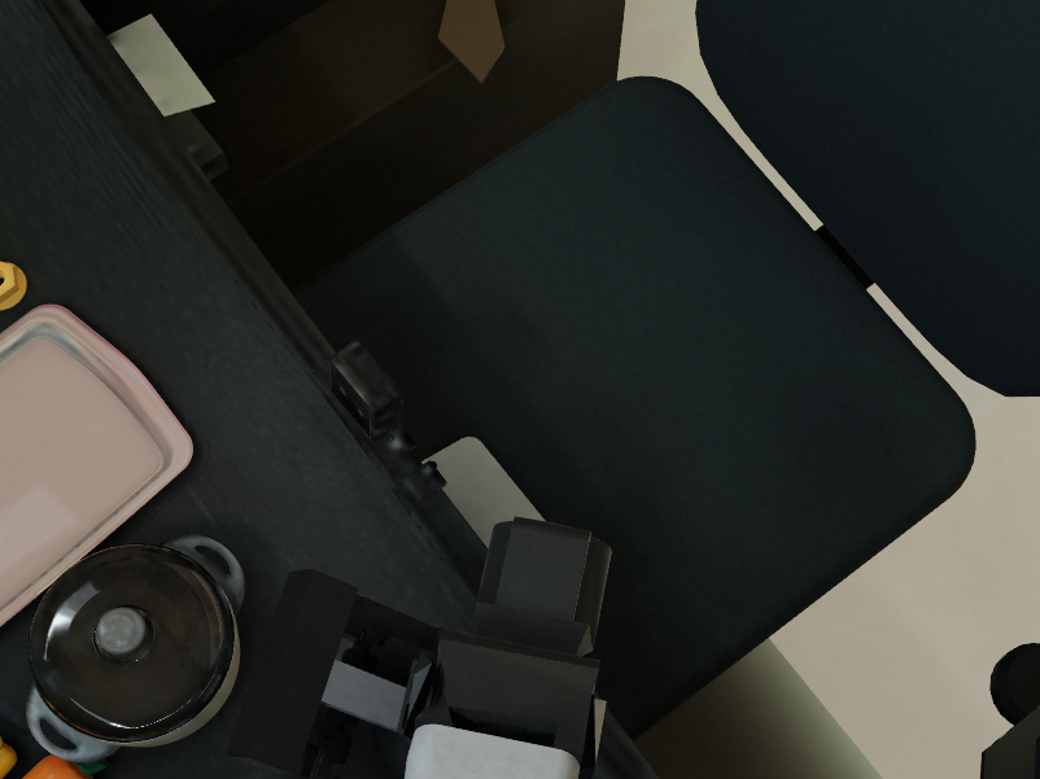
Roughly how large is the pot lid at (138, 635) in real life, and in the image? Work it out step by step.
Actual span ~ 11.5 cm
Edge pixels: (57, 717), (205, 569)
Span in pixels = sqrt((205 - 57)**2 + (717 - 569)**2) = 209 px
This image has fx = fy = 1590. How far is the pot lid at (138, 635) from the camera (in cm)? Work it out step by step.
Distance = focal length * actual span / span in pixels = 1590 * 11.5 / 209 = 87.5 cm
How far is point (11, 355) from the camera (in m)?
1.01
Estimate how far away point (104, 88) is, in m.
1.08
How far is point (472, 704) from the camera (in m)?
0.62
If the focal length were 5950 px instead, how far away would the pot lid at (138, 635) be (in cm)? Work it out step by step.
Distance = focal length * actual span / span in pixels = 5950 * 11.5 / 209 = 327.4 cm
